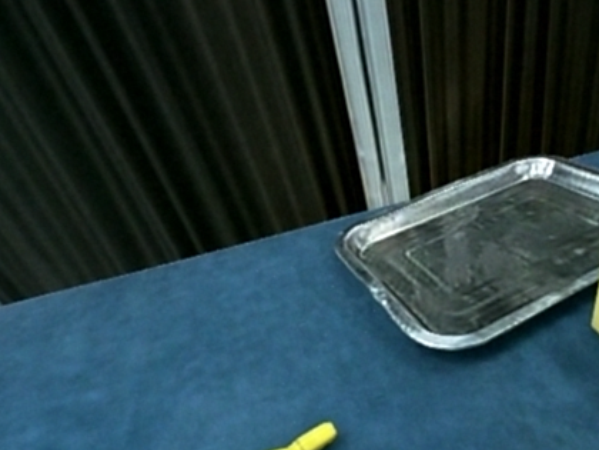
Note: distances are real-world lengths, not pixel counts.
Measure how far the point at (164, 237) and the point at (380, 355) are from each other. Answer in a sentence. It's about 0.351 m.
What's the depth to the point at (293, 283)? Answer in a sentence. The depth is 0.349 m.
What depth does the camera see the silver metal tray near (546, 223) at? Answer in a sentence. The camera is 0.320 m from the silver metal tray near (546, 223).
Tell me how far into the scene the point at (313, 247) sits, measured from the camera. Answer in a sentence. The camera is 0.392 m from the point at (313, 247).
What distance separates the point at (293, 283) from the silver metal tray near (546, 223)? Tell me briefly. roughly 0.225 m
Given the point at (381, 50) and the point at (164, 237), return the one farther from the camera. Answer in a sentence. That would be the point at (164, 237).
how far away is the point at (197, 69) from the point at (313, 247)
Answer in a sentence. It comes to 0.212 m.
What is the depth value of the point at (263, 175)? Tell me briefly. Around 0.505 m.
